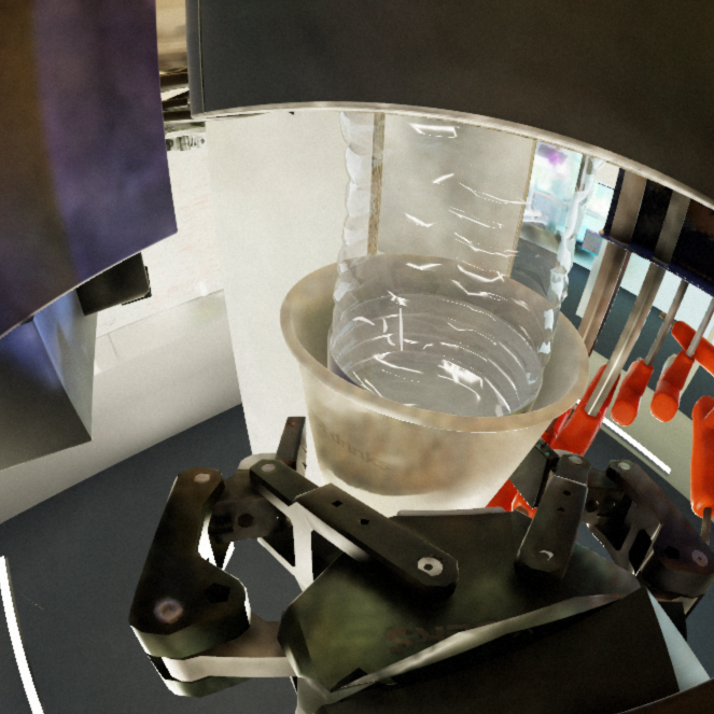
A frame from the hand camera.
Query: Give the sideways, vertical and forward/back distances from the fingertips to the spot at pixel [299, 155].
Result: 58 millimeters left, 164 millimeters up, 218 millimeters forward
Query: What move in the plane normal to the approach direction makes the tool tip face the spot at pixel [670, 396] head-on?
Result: 169 millimeters right, 14 millimeters up
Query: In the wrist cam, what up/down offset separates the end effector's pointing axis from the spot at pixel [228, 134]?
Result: 220 millimeters up
